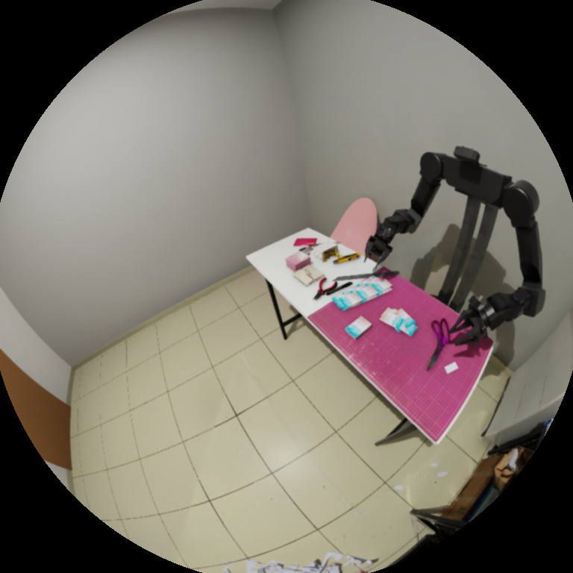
Prompt: Is it the pink gift box at [295, 265] or the purple-handled scissors at [433, 359] that's closer to the camera?
Response: The purple-handled scissors

Prompt: Measure the pink gift box at [295, 265] to the purple-handled scissors at [433, 359], straight line.
Response: 67.8 cm

Prompt: What distance is the pink cutting mat at [424, 391] from the camera at?
Response: 44.2 cm

Prompt: Please give distance of the pink cutting mat at [424, 391] from the spot at pixel [471, 225].
Response: 72.4 cm

